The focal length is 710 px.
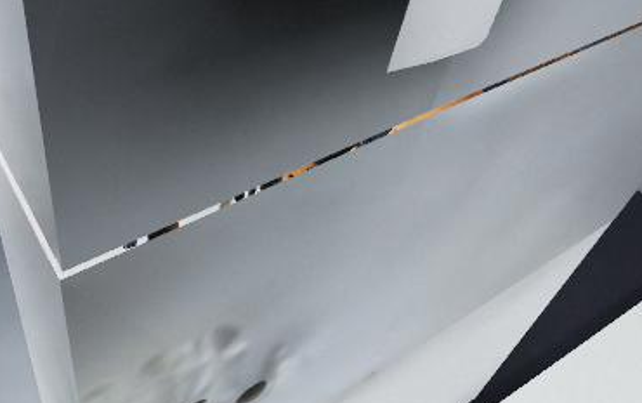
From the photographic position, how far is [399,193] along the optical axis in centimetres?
68.2

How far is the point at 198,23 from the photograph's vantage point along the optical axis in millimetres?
360

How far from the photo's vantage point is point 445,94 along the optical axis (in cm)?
59.6

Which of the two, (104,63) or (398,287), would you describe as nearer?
(104,63)

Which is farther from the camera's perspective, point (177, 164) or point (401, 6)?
point (401, 6)

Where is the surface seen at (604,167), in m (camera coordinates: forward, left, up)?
(1.107, -0.442, 0.054)

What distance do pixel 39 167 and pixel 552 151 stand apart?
670 millimetres

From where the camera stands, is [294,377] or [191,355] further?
[294,377]

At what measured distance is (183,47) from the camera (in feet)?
1.199

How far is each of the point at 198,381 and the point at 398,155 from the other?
0.968 feet

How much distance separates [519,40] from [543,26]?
30mm

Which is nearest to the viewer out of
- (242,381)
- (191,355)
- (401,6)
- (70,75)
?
(70,75)

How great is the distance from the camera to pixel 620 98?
901 millimetres

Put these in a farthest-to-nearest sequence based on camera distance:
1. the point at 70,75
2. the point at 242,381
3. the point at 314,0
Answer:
the point at 242,381, the point at 314,0, the point at 70,75

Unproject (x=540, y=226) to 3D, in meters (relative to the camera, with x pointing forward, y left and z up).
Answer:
(1.121, -0.345, -0.038)

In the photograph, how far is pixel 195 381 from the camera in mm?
694

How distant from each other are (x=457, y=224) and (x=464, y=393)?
1.172 metres

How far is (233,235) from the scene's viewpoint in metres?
0.537

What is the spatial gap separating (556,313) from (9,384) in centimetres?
189.2

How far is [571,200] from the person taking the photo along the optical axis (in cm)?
112.7

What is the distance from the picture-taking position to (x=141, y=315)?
21.09 inches

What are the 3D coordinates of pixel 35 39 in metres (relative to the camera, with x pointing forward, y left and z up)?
(0.306, 0.125, 0.071)

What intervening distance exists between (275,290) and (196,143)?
25.9 cm
